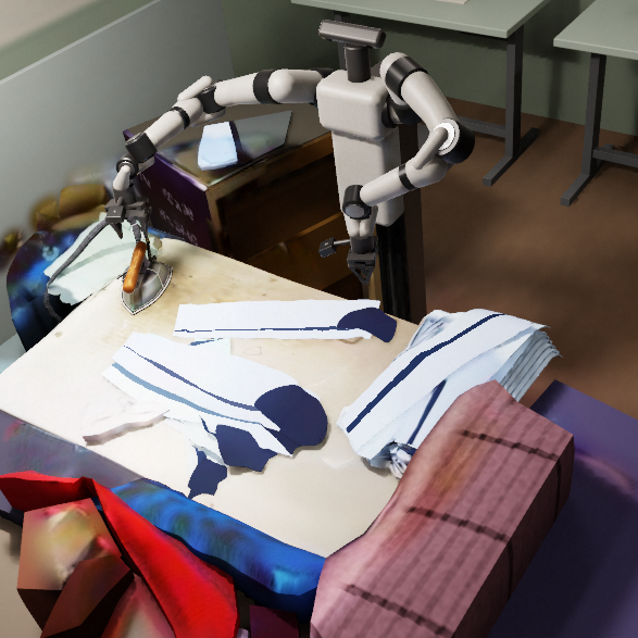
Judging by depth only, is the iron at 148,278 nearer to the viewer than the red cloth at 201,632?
No.

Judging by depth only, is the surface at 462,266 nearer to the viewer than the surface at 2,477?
No.

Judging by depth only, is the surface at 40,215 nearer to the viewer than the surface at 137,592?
No.

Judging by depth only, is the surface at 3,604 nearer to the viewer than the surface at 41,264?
Yes.

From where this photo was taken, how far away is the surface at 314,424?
6.6 ft.

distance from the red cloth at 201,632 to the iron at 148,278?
3.6 ft.

